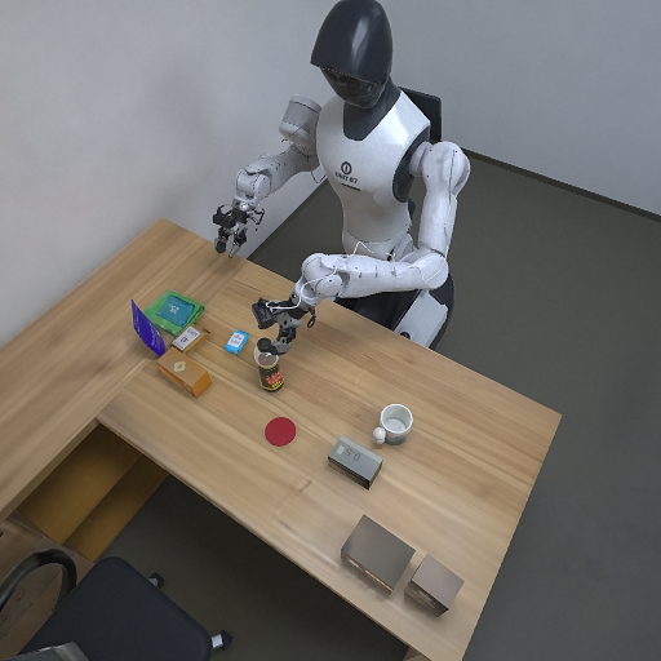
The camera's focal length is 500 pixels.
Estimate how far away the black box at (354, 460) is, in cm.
131.7
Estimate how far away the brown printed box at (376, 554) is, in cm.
113.1
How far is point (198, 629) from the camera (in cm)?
148.6
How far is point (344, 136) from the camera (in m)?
1.38
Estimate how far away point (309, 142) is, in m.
1.54
